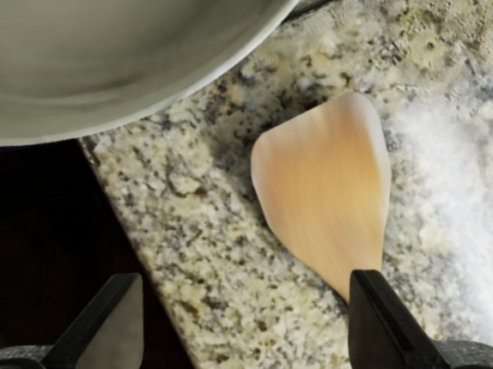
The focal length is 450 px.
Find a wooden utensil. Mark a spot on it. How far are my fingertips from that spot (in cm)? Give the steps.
Where the fingertips would meet: at (247, 310), depth ≈ 10.6 cm
Wooden utensil: at (320, 211), depth ≈ 28.9 cm
Forward = object depth − fingertip depth = 28.9 − 10.6 = 18.3 cm
Right of the fingertips ≈ 4.3 cm
Down from the fingertips ≈ -0.4 cm
Total distance = √(forward² + right² + down²) = √(18.3² + 4.3² + (-0.4)²) = 18.8 cm
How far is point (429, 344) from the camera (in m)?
0.070
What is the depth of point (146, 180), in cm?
29.0
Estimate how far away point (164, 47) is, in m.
0.215
